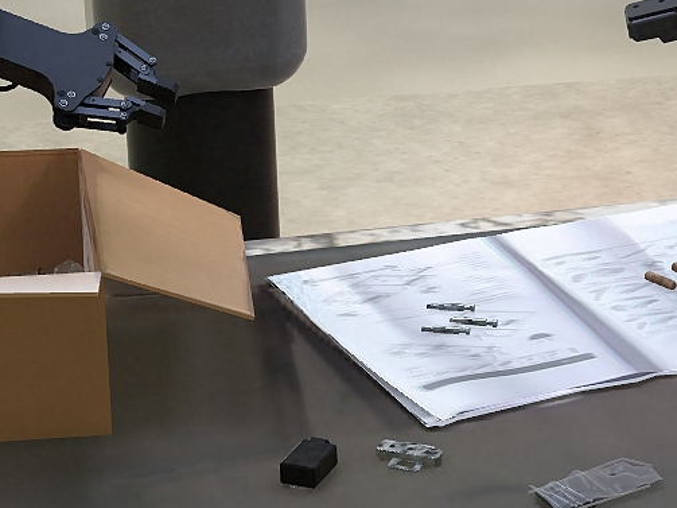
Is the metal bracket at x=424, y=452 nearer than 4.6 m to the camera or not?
yes
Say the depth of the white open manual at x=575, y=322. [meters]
around 2.8 m
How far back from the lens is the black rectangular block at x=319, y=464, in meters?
around 2.6 m
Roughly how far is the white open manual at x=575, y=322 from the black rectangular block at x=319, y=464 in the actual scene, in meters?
around 0.3 m
